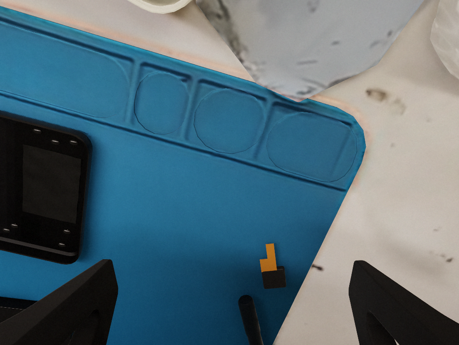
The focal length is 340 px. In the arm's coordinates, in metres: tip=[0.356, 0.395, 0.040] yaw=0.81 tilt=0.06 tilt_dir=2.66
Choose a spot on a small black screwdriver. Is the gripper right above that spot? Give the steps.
Small black screwdriver: at (256, 338)
Where the gripper would land: (235, 191)
Error right in the picture: about 0.012 m
Error up in the picture: about -0.088 m
Picture right, in the arm's axes = (cos(yaw), sin(yaw)) = (cos(0.81), sin(0.81)) = (0.689, 0.724)
Picture up, in the arm's axes = (-sin(yaw), cos(yaw)) = (-0.724, 0.689)
Move = error right * picture right + error up * picture up = 0.012 * (0.689, 0.724) + (-0.088) * (-0.724, 0.689) = (0.072, -0.052) m
Goal = tip + move = (0.356, 0.395) + (0.072, -0.052) = (0.428, 0.343) m
Distance to move = sqrt(0.072^2 + (-0.052)^2) = 0.089 m
Lined up (within 0.02 m)? 0.089 >= 0.02, so no
